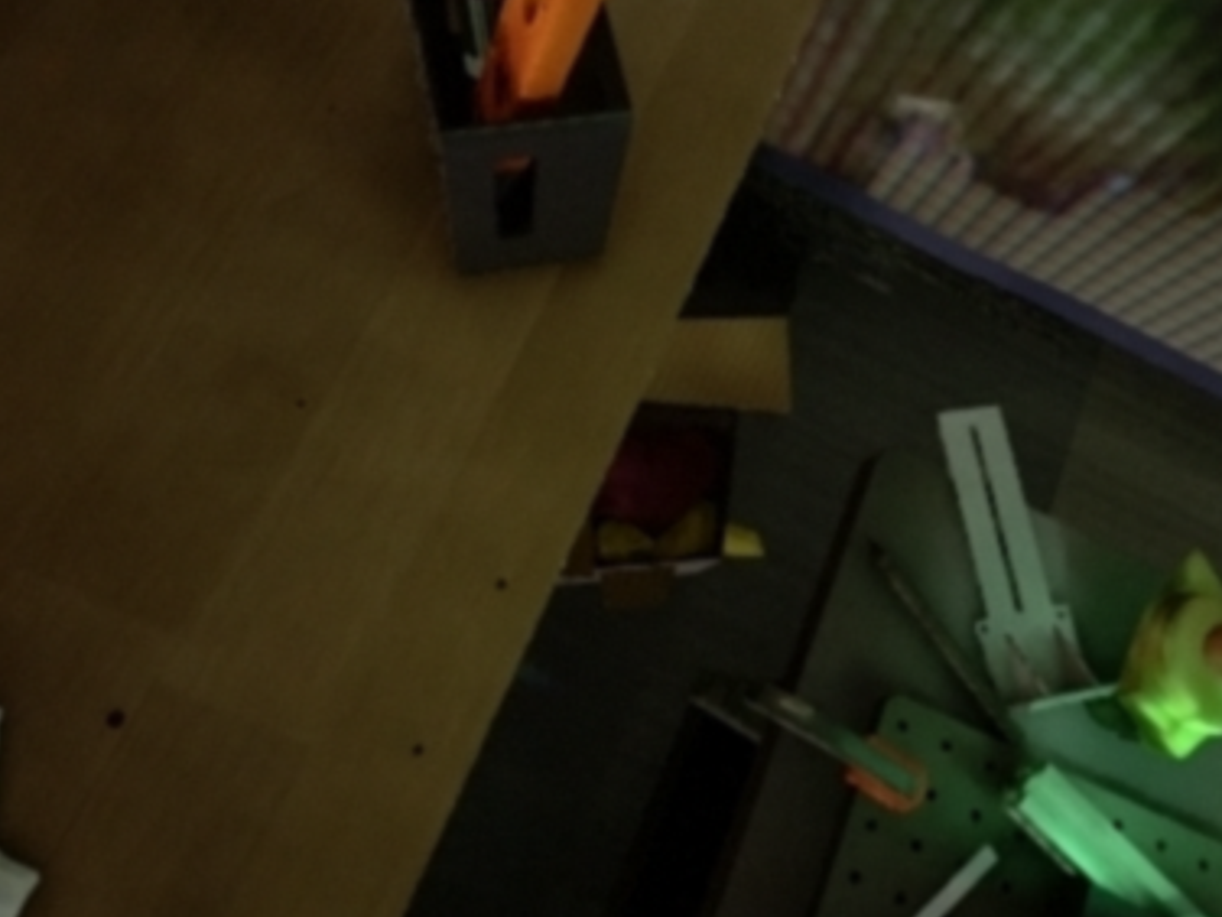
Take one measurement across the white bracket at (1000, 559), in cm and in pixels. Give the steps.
Real span ~ 17.4 cm
Edge pixels: (938, 413), (1062, 703)
Span in the image = sqrt((1062 - 938)**2 + (703 - 413)**2) = 315 px
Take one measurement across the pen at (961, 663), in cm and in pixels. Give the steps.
Real span ~ 13.2 cm
Edge pixels: (868, 539), (1021, 744)
Span in the image = sqrt((1021 - 868)**2 + (744 - 539)**2) = 256 px
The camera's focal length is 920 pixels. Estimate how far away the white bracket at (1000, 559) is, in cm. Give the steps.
Distance = focal length * real span / span in the image = 920 * 17.4 / 315 = 50.8 cm
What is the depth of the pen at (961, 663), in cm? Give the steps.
Distance = focal length * real span / span in the image = 920 * 13.2 / 256 = 47.4 cm
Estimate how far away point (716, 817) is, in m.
0.591
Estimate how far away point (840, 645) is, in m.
0.503
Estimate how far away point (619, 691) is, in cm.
126.9
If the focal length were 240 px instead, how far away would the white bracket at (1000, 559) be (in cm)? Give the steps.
Distance = focal length * real span / span in the image = 240 * 17.4 / 315 = 13.3 cm
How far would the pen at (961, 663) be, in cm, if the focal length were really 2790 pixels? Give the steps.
Distance = focal length * real span / span in the image = 2790 * 13.2 / 256 = 143.9 cm
